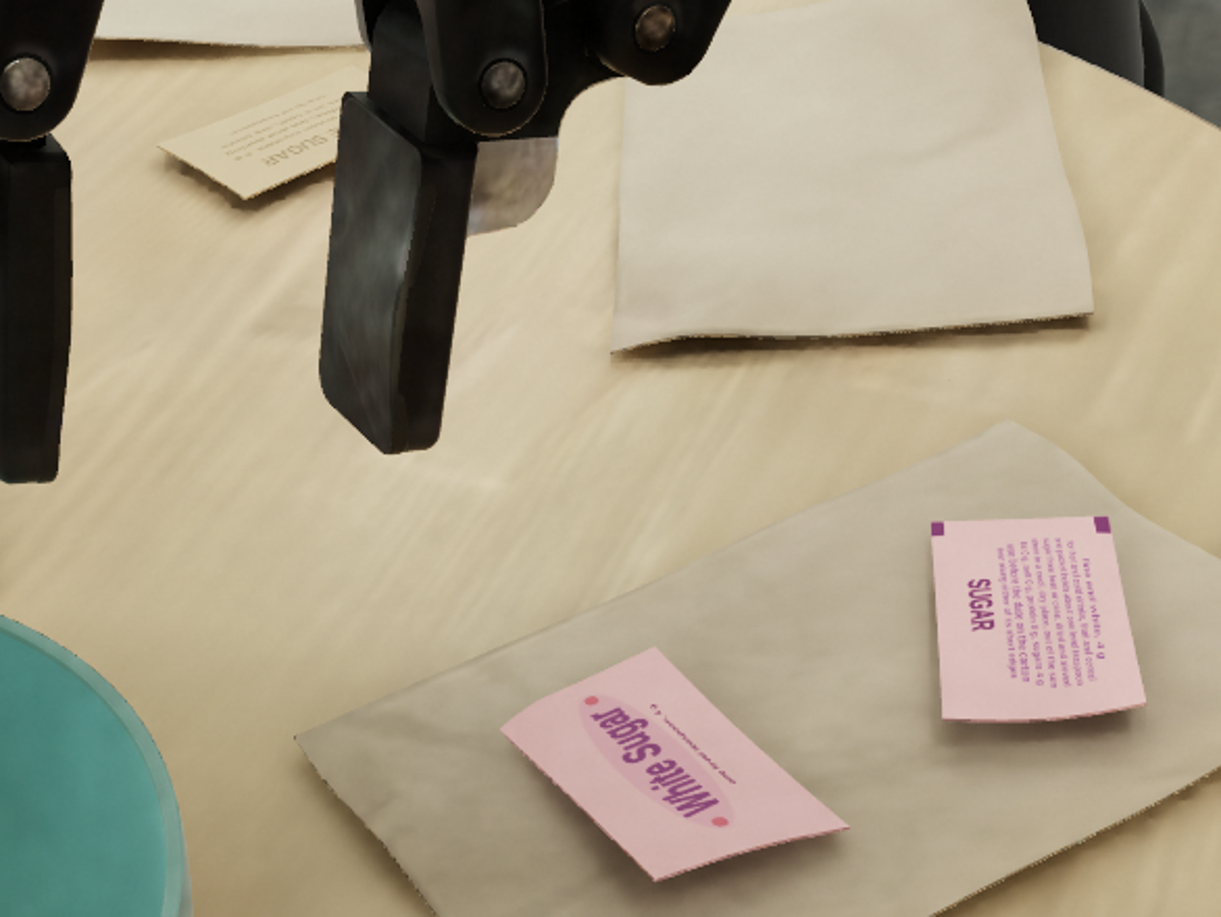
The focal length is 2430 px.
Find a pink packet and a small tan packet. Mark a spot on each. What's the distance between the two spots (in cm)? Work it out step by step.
Pink packet: at (1053, 615), depth: about 43.8 cm
Small tan packet: at (309, 124), depth: about 62.6 cm
Difference in the image plane: about 21.0 cm
Depth difference = 62.6 - 43.8 = 18.8 cm
Distance = sqrt(difference in the image plane^2 + depth difference^2) = sqrt(21.0^2 + 18.8^2) = 28.2 cm
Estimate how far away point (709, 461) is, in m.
0.50
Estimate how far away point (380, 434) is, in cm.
28.6
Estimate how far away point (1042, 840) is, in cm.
40.1
